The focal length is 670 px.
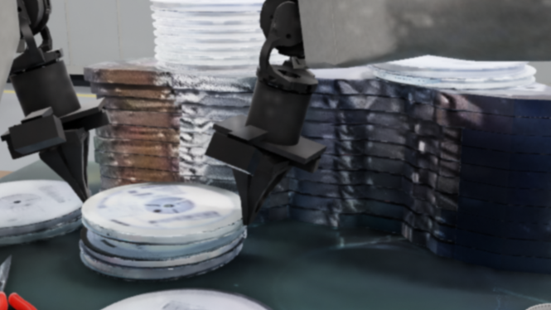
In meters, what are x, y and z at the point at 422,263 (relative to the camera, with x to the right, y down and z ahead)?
(0.153, 0.113, 0.696)

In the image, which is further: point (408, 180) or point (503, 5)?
point (408, 180)

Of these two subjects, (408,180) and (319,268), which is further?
(408,180)

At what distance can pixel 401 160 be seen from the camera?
75.1cm

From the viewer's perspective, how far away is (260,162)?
659 millimetres

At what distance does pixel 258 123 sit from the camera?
655mm

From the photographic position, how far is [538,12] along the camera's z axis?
383 millimetres

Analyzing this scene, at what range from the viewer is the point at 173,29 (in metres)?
0.77

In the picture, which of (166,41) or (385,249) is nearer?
(385,249)

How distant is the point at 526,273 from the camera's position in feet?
2.20

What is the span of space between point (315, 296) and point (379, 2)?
0.930 ft

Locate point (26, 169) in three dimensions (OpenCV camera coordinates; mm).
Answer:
(-383, 22, 1037)

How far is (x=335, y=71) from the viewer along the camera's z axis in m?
0.79

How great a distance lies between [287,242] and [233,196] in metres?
0.08

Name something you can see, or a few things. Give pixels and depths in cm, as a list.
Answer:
- piled reel (157, 15): 79.1 cm
- white reel (107, 210): 70.5 cm

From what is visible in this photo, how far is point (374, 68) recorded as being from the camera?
728 millimetres

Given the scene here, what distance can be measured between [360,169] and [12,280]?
0.39 metres

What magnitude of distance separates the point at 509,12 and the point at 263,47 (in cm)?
27.1
